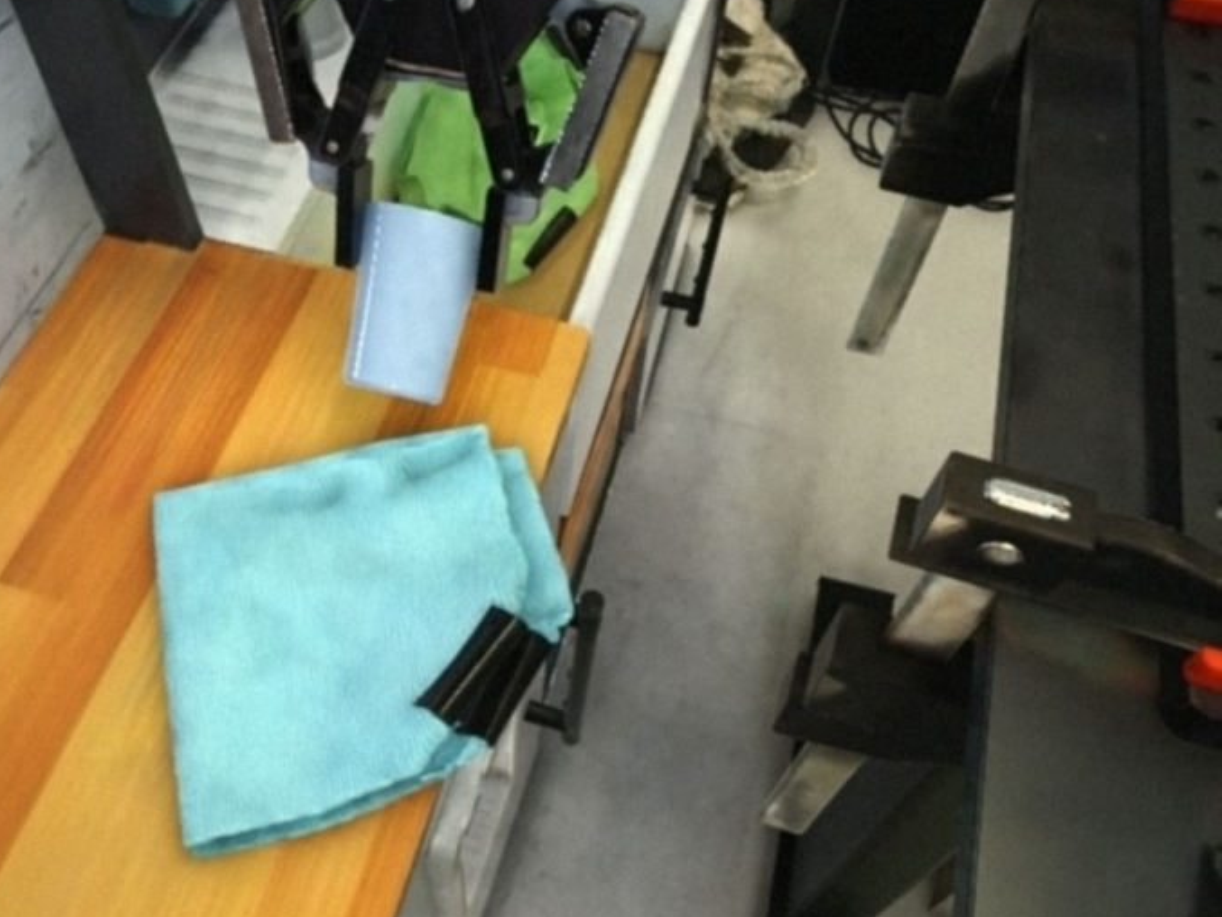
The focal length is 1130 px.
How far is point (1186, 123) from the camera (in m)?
0.367
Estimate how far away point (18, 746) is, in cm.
41.5
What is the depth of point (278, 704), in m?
0.414
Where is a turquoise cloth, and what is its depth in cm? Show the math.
Location: (316, 666)
Endpoints: (166, 679), (568, 586)
Size in the image = √((568 - 166)² + (679 - 586)²) = 413 px
Real size ≈ 15.6 cm
Distance from the camera = focal length · real size / size in the image = 1130 · 15.6 / 413 = 42.7 cm
